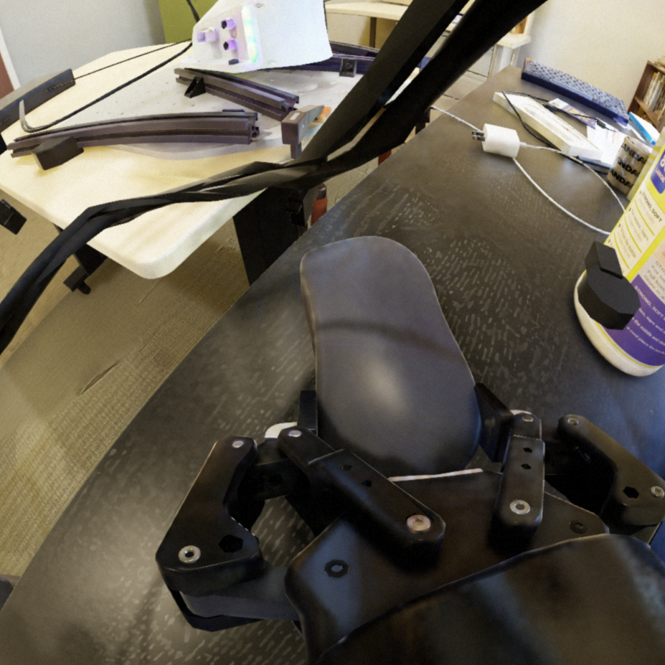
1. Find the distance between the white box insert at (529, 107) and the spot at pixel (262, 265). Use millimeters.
542mm
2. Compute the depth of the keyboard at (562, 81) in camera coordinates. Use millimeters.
622mm
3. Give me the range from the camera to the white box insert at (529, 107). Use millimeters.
481mm
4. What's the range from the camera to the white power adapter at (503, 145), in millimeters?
363mm
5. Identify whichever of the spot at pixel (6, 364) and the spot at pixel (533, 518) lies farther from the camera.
the spot at pixel (6, 364)
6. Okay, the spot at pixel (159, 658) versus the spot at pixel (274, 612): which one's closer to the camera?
the spot at pixel (274, 612)
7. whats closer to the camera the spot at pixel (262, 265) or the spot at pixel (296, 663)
the spot at pixel (296, 663)
